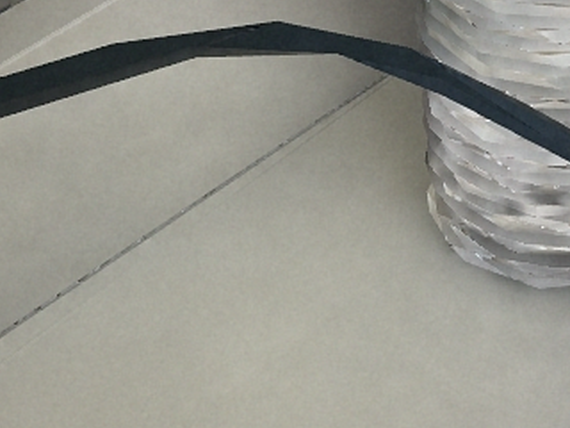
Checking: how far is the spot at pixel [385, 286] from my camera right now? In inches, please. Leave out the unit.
28
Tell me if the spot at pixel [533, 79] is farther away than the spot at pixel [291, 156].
no
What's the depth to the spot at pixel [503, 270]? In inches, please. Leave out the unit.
28
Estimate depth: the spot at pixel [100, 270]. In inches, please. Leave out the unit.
28
